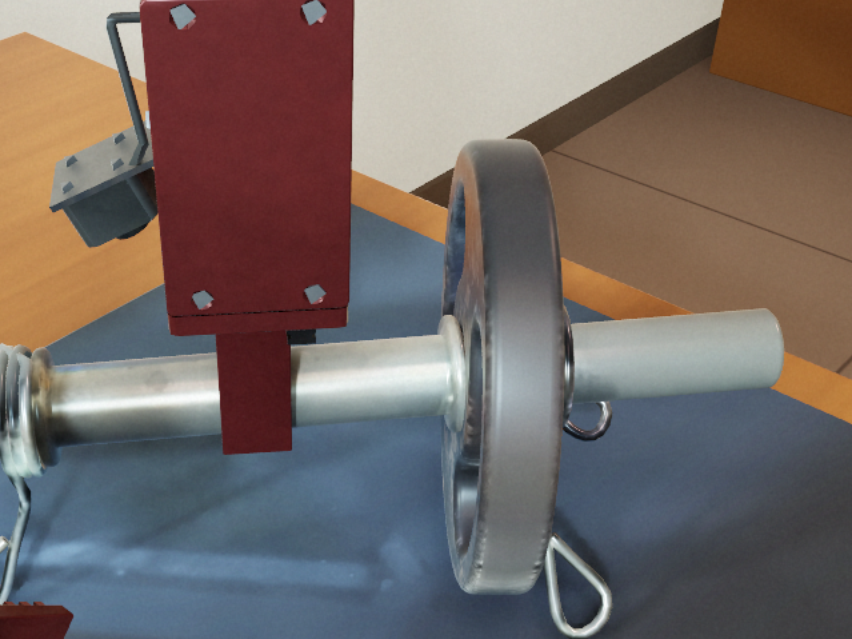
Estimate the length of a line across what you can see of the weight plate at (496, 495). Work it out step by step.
Physical size ~ 13.9 cm
Edge pixels: (502, 139), (502, 594)
Apparent size = 594 - 139 = 455 px
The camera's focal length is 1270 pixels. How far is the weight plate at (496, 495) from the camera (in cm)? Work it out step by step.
Distance from the camera = focal length * physical size / apparent size = 1270 * 13.9 / 455 = 38.8 cm
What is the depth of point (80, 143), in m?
0.721
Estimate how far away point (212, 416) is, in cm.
40.7
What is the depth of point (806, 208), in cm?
216.0
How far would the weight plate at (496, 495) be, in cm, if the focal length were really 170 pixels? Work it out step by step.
Distance from the camera = focal length * physical size / apparent size = 170 * 13.9 / 455 = 5.2 cm
